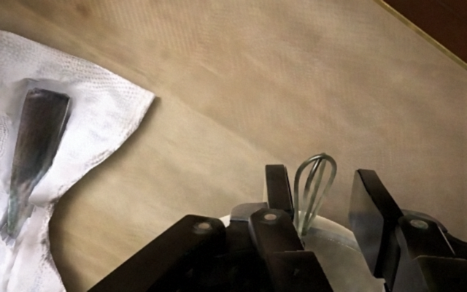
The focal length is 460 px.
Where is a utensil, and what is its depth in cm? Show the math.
Location: (37, 105)
Opposite edges: (13, 158), (48, 168)
Apparent size = √((48 − 13)² + (168 − 158)²) = 36 px
Real size ≈ 1.8 cm
Depth = focal length × real size ÷ apparent size = 460 × 1.8 ÷ 36 = 23.0 cm
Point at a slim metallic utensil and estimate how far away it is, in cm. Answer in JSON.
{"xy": [302, 232], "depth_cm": 19.5}
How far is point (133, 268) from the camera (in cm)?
10.3
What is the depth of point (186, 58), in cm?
22.2
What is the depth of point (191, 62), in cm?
22.2
